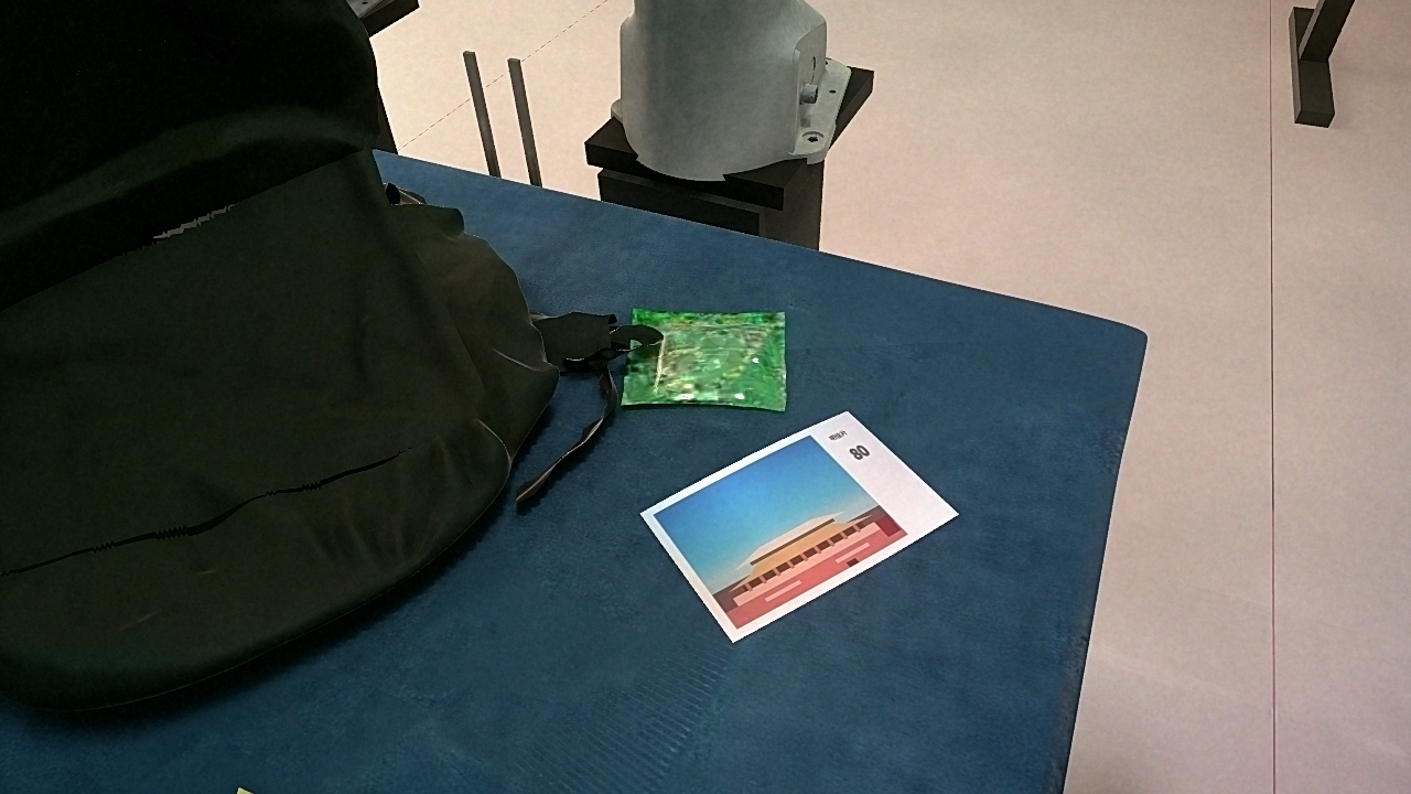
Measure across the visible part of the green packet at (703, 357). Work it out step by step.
Real size ≈ 9.7 cm
Opposite edges: (627, 355), (784, 361)
Apparent size = √((784 - 627)² + (361 - 355)²) = 157 px
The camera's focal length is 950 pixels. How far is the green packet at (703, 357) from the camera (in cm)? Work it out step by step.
Depth = focal length × real size / apparent size = 950 × 9.7 / 157 = 58.7 cm
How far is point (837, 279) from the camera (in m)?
0.640
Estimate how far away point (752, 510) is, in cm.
49.9
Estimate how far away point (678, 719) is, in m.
0.419
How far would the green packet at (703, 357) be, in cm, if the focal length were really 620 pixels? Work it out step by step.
Depth = focal length × real size / apparent size = 620 × 9.7 / 157 = 38.3 cm
